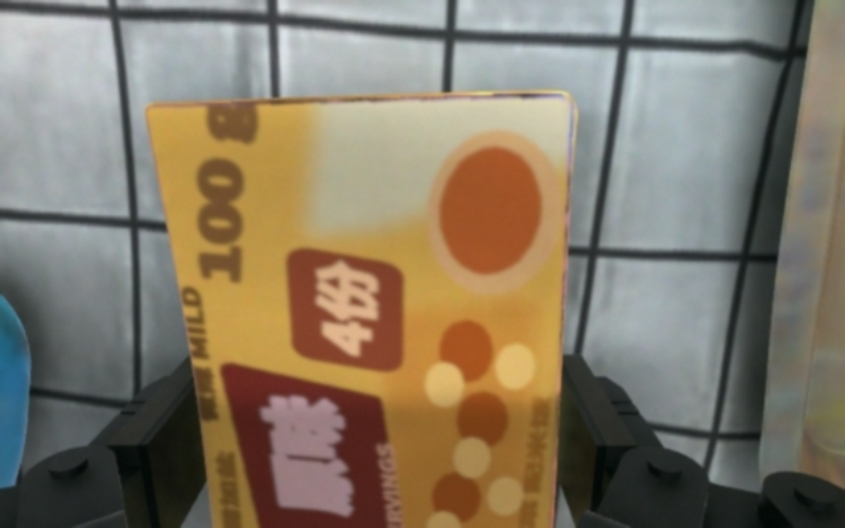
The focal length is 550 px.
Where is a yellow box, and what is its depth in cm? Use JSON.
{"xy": [407, 411], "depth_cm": 10.6}
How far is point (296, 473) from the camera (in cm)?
11.1
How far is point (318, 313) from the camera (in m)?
0.101
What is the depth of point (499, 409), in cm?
10.6
